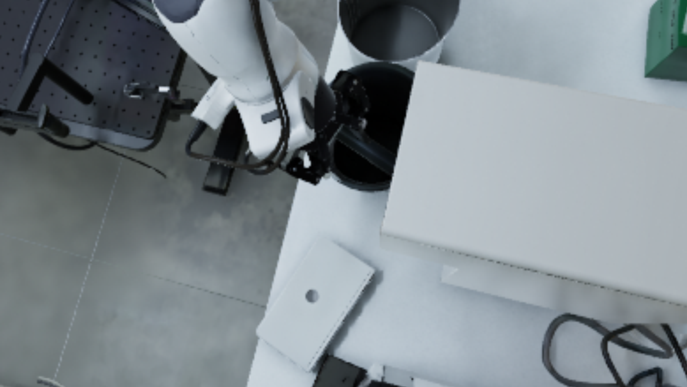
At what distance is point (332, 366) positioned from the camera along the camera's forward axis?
91.5 cm

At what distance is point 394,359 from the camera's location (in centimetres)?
94.8

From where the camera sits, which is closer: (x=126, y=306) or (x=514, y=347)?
(x=514, y=347)

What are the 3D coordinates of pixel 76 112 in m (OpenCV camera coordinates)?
(-0.496, -0.151, 1.140)

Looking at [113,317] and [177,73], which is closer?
[177,73]

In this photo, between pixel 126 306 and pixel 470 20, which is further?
pixel 126 306

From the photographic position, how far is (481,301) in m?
0.958

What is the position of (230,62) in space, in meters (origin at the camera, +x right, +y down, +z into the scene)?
(-0.100, -0.115, 0.552)

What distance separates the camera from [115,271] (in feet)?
6.103

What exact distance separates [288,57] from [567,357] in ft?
2.022

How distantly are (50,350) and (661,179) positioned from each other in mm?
1748

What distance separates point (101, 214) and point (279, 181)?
1.838 ft

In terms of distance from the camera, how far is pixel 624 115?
0.607 m

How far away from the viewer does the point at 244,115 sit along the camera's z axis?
0.619 m

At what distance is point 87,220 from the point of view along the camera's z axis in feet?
6.217

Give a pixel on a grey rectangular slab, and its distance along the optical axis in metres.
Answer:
(301, 341), 0.933 metres

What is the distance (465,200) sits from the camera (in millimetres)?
597

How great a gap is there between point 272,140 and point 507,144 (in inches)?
8.60
